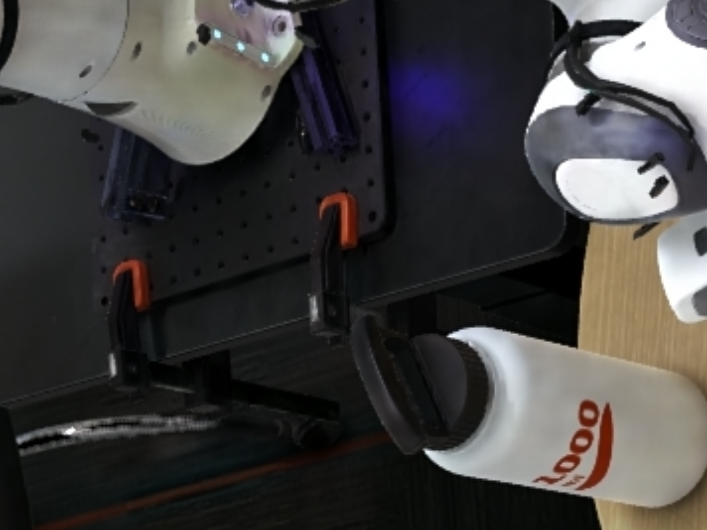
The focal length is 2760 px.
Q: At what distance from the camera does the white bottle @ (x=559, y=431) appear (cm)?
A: Maybe 166 cm.
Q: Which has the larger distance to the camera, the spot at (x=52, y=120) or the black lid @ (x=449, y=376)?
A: The spot at (x=52, y=120), by depth.
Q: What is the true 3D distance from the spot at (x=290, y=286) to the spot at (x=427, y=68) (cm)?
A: 19 cm
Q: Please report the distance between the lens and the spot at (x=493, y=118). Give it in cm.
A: 194 cm.
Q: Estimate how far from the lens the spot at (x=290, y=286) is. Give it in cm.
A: Its depth is about 205 cm.
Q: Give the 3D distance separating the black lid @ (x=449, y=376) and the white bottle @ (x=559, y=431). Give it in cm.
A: Roughly 8 cm.
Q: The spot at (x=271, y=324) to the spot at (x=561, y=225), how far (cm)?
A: Just about 27 cm.
